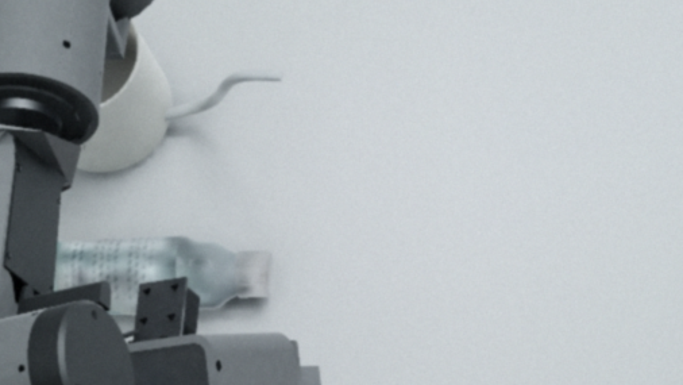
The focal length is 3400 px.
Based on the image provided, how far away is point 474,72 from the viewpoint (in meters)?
1.943

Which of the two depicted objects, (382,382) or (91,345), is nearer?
(91,345)

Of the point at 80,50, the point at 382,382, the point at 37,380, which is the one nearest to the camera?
the point at 37,380

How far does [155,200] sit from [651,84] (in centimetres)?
28.9

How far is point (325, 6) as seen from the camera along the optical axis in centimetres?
197.0

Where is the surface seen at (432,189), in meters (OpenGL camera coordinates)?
(0.051, 0.002, -1.922)

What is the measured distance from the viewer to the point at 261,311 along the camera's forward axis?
1.911 meters

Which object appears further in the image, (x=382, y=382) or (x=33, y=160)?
(x=382, y=382)

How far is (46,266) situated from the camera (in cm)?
150.5

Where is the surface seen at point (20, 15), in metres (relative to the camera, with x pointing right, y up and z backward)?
(-0.144, 0.079, -1.526)

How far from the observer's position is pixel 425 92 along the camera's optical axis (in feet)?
6.374

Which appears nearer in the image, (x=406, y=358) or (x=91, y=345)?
(x=91, y=345)

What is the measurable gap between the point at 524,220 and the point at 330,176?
11.5 centimetres

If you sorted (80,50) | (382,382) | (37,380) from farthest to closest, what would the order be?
1. (382,382)
2. (80,50)
3. (37,380)

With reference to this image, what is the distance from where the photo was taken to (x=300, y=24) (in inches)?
77.46

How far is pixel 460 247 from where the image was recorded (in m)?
1.908

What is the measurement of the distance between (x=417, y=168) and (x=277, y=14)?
12.8 cm

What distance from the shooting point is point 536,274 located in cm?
189.7

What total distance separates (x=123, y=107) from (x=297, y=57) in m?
0.126

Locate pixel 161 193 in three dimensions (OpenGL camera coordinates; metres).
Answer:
(-0.103, -0.001, -1.943)

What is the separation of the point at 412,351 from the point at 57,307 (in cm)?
47.5

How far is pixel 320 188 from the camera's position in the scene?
76.04 inches
